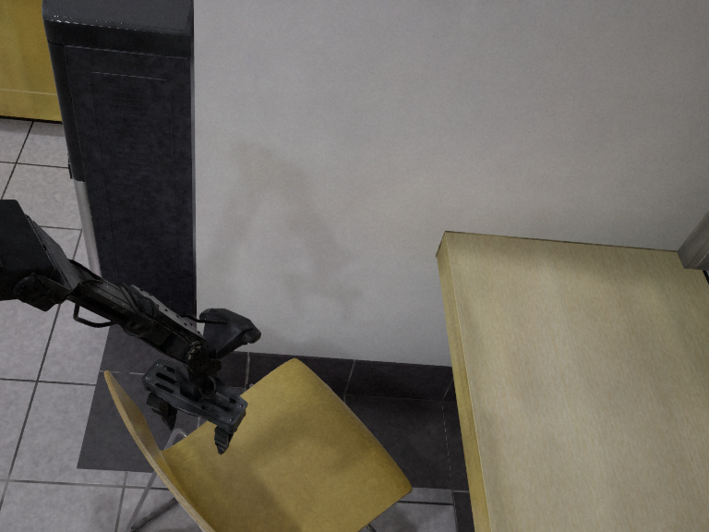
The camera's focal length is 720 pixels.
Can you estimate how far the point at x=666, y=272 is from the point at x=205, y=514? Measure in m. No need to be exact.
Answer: 1.1
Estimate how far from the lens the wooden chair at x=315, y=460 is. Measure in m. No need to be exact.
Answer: 1.5
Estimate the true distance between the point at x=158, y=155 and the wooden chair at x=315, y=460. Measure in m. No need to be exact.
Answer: 0.8
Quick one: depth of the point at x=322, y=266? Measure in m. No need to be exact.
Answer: 1.7
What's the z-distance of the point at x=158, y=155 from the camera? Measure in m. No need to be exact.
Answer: 1.7
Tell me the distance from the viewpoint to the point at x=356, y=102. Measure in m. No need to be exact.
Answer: 1.4
